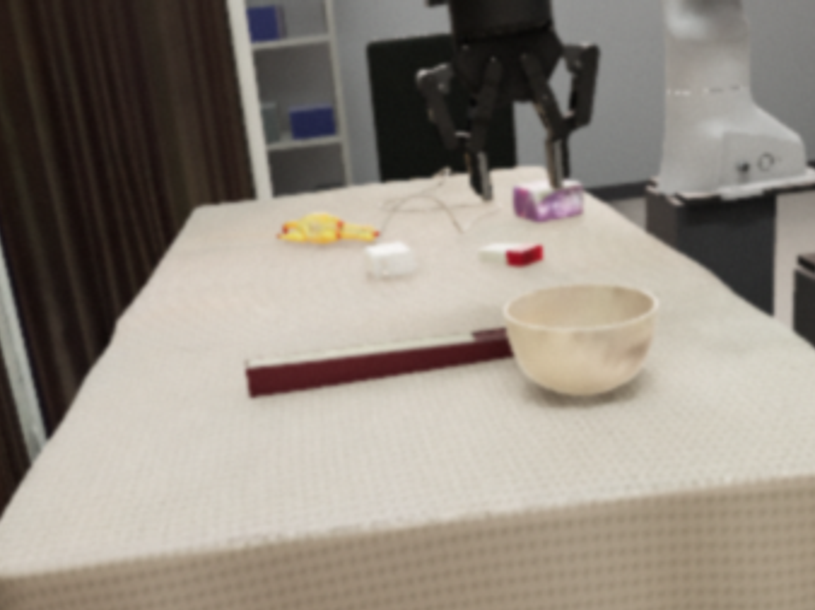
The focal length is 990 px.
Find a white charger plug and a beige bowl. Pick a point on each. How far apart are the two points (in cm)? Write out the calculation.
White charger plug: at (403, 259), depth ≈ 113.2 cm
Beige bowl: at (601, 319), depth ≈ 80.3 cm
Gap in the image plane ≈ 17.6 cm
Depth gap = 113.2 - 80.3 = 32.9 cm
Distance = sqrt(gap in the image plane^2 + depth gap^2) = sqrt(17.6^2 + 32.9^2) = 37.3 cm
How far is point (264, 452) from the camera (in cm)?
71.2
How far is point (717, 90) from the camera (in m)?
1.32
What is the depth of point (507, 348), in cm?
83.8
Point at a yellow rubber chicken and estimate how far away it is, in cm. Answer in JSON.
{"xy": [321, 227], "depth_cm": 131.8}
